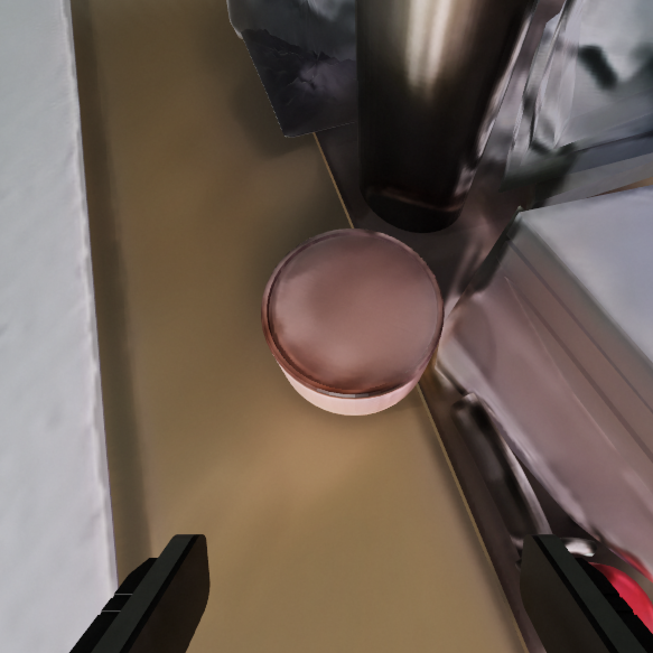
[request] distance from the pink round tin seen at x=326, y=406 to the metal thermos bottle seen at x=446, y=52, in centimeters? Roughly is fine.
[reply] 16
[request] Between the pink round tin seen at x=326, y=406 and pixel x=276, y=10, which is nearer the lens?
[reply] pink round tin seen at x=326, y=406
[request] Measure the straight-line distance from pixel x=638, y=48 to pixel x=552, y=156. I need it in centimeters. Roughly is fine.
[reply] 6
[request] Please determine whether pixel x=36, y=103 is closer to the camera than the metal thermos bottle seen at x=446, y=52.
[reply] no
[request] Which one is less deep in the scene, pixel x=25, y=258 or pixel x=638, y=48?
[reply] pixel x=638, y=48
[request] Taking pixel x=552, y=156 as the closer one, how much farther is pixel x=46, y=93, in centimeters? Roughly is fine.
[reply] 11
[request] Does pixel x=607, y=454 fall at a range of less than 30 cm from the camera?
[reply] yes
[request] what's the real distance pixel x=36, y=103 to pixel x=607, y=454
I need it in centimeters. Roughly is fine.
[reply] 45
